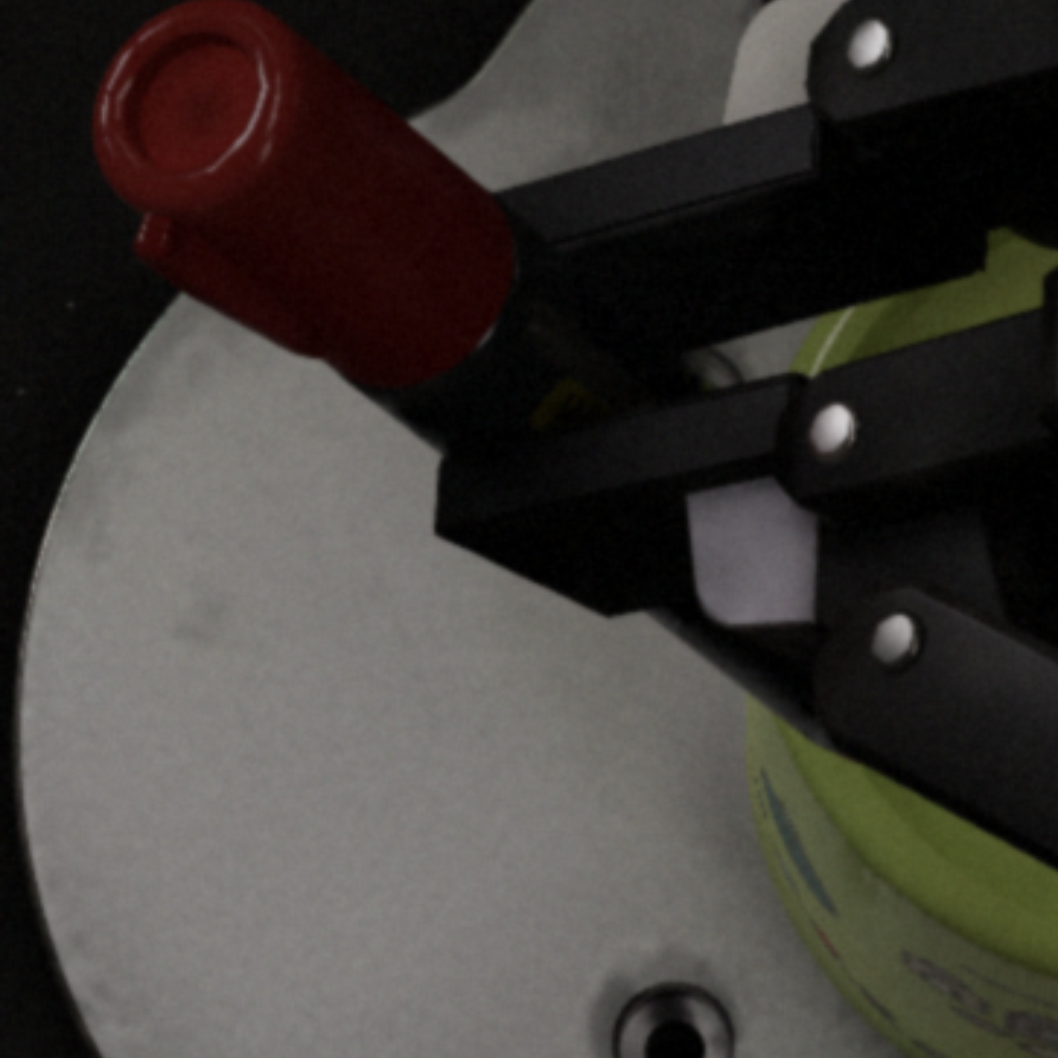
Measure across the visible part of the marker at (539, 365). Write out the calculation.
True size ~ 1.7 cm
Opposite edges: (462, 460), (603, 287)
Size in the image = sqrt((603 - 462)**2 + (460 - 287)**2) = 223 px
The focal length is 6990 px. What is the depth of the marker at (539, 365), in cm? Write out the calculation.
Distance = focal length * true size / size in the image = 6990 * 1.7 / 223 = 53.3 cm
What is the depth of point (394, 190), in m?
0.504
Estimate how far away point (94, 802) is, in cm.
75.0
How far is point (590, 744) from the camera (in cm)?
75.2
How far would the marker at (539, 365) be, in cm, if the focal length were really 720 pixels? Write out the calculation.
Distance = focal length * true size / size in the image = 720 * 1.7 / 223 = 5.5 cm
